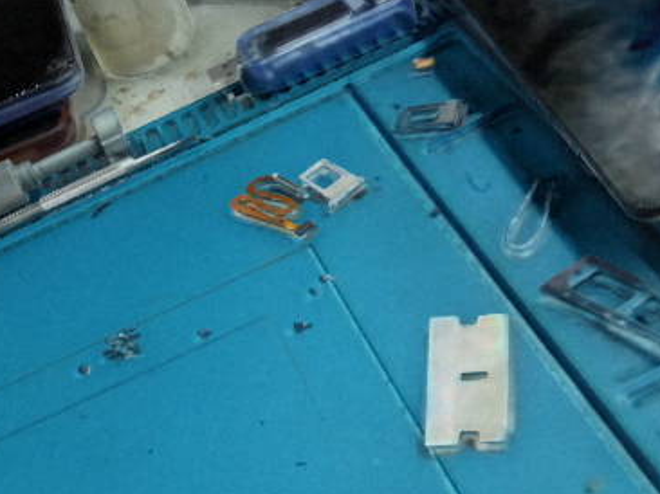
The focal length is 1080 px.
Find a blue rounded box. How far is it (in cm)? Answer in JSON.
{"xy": [356, 9], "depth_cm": 35.4}
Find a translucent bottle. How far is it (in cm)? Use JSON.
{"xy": [150, 29], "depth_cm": 38.8}
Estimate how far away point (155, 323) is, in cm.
31.1
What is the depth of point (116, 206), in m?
0.356
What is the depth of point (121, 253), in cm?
33.8
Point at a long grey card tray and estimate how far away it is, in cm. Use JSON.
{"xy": [588, 267], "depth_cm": 26.7}
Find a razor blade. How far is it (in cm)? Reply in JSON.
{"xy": [476, 348], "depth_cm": 26.2}
